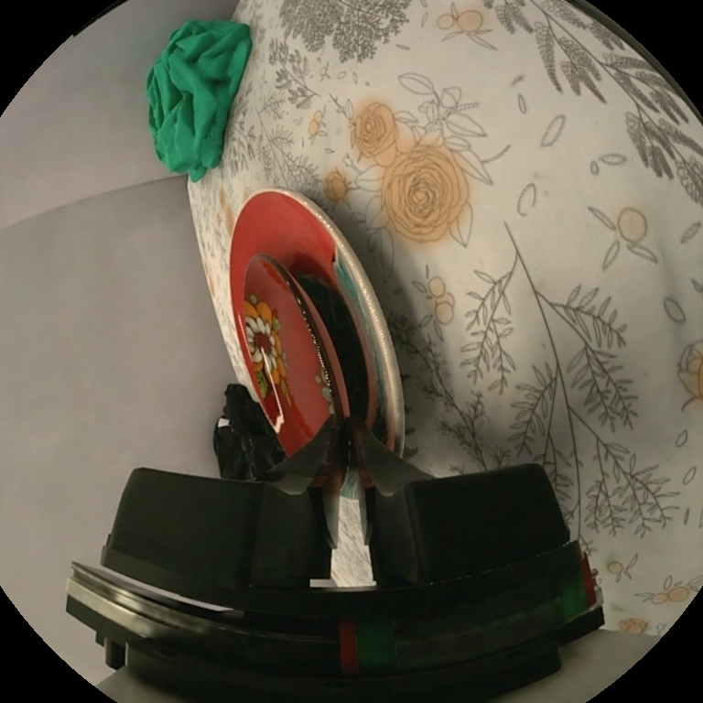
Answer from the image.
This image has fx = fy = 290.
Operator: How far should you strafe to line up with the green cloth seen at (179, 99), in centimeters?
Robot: Estimate: 17.5 cm left.
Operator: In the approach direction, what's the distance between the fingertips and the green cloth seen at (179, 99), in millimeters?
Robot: 253 mm or so.
